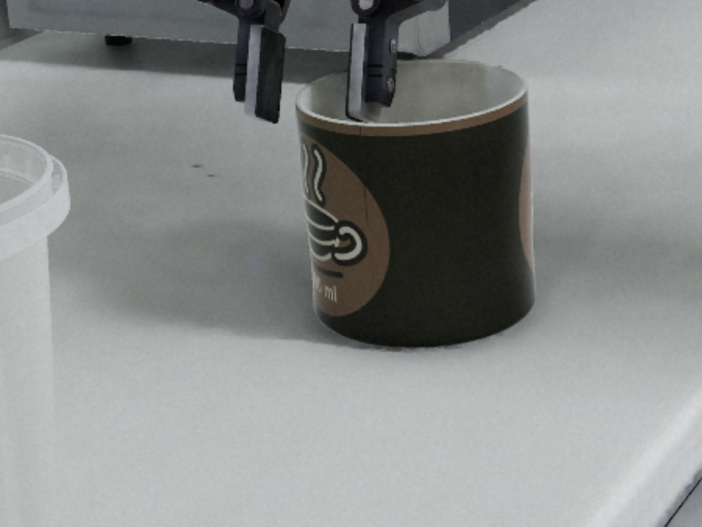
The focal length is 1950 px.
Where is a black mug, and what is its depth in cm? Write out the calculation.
Location: (452, 138)
Opposite edges: (305, 209), (533, 197)
Size in the image = sqrt((533 - 305)^2 + (209 - 197)^2) = 228 px
Real size ≈ 8.7 cm
Distance = focal length * real size / size in the image = 1950 * 8.7 / 228 = 74.4 cm
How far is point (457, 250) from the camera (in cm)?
72.4
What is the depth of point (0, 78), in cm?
118.1
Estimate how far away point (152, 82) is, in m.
1.141
